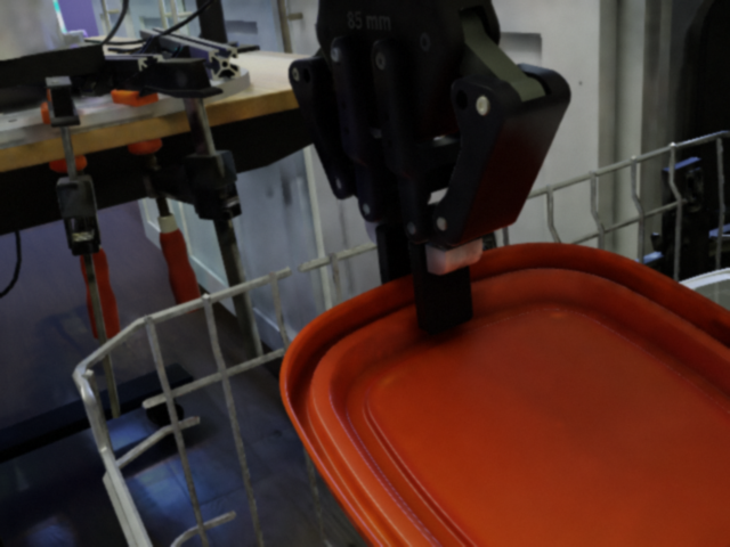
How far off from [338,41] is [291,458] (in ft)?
4.204

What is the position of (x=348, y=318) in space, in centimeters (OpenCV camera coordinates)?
(-0.6, 1.7, 28.8)

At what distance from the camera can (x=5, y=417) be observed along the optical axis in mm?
1713

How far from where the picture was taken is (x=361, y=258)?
1.132 metres

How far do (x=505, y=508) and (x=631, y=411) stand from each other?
0.206 ft

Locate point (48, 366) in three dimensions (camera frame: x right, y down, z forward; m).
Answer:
(-0.792, 0.233, 1.921)

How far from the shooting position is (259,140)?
67.3 cm

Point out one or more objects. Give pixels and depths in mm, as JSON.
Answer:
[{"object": "dishwasher rack", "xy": [87, 385], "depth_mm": 345}]

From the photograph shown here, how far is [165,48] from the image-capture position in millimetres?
865

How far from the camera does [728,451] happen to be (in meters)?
0.243

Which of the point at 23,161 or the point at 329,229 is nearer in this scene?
the point at 23,161

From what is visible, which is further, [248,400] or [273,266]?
[248,400]

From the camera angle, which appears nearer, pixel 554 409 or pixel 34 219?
pixel 554 409

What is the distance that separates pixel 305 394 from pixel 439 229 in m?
0.072

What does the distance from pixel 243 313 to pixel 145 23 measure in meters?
1.366

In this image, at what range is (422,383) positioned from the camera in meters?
0.268

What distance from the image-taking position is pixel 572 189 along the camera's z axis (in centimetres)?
69.4

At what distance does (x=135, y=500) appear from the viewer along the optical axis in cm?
139.2
